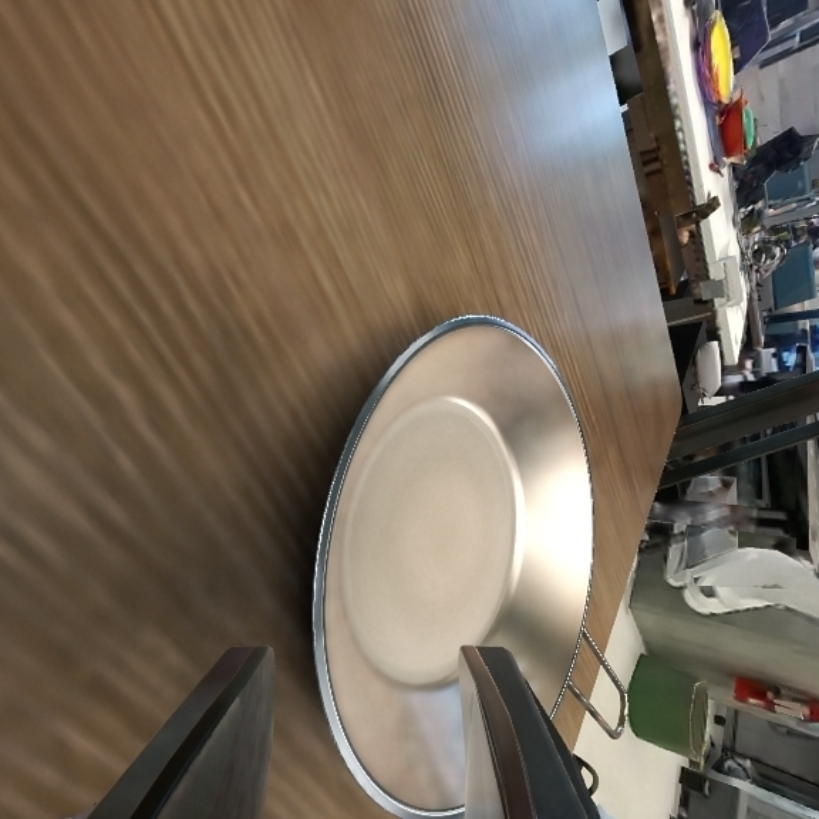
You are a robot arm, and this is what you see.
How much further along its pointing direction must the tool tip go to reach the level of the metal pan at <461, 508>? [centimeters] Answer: 9 centimeters
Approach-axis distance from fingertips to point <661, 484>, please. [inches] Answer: 11 inches
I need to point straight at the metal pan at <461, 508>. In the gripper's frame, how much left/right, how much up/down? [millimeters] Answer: right by 24 millimeters; up by 15 millimeters
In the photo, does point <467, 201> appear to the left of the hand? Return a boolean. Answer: false
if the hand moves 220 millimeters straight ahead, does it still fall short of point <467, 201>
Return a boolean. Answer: false
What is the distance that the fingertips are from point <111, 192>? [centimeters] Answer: 10 centimeters
